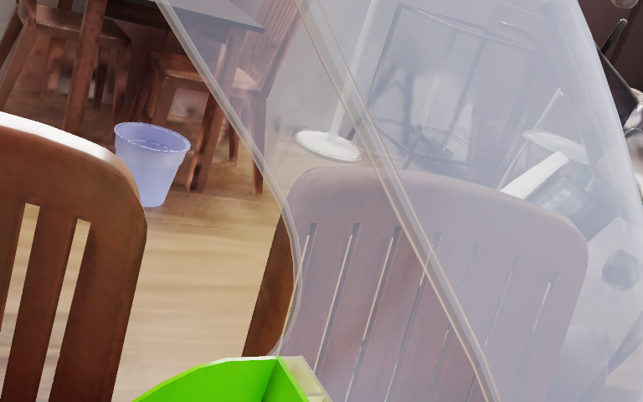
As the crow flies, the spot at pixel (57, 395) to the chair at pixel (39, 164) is 21cm.
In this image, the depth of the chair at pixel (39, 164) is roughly 62cm.
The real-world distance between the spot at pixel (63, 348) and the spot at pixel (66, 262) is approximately 8cm.
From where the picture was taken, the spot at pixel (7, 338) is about 180cm away.
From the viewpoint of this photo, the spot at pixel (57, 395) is 68cm away.
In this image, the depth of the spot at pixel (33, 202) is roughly 63cm.
